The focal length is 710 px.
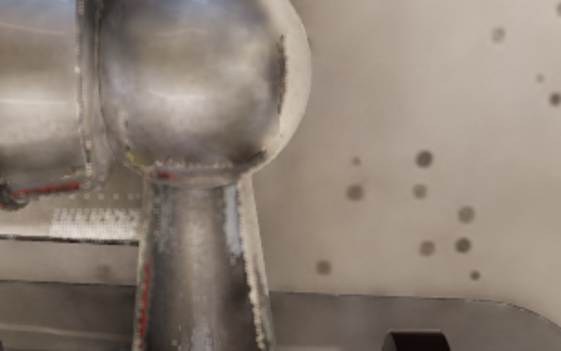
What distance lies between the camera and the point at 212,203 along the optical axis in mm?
79

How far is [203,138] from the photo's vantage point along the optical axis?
68 mm

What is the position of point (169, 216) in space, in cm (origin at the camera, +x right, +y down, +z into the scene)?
(-1.3, 0.5, 8.0)

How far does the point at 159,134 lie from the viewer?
67 millimetres

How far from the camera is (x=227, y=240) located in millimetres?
82

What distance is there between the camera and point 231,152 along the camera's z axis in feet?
0.229

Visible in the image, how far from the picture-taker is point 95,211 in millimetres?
104

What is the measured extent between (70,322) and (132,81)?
70 millimetres

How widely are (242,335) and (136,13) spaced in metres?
0.043

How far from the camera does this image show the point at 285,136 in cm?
7.4

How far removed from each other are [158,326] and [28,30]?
0.134 ft

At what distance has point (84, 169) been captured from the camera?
69mm

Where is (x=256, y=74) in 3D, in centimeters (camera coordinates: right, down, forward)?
(-0.2, -0.9, 6.7)

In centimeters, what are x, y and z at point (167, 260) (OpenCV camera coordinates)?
(-1.3, 1.0, 8.3)

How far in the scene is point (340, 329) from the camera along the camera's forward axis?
128 millimetres
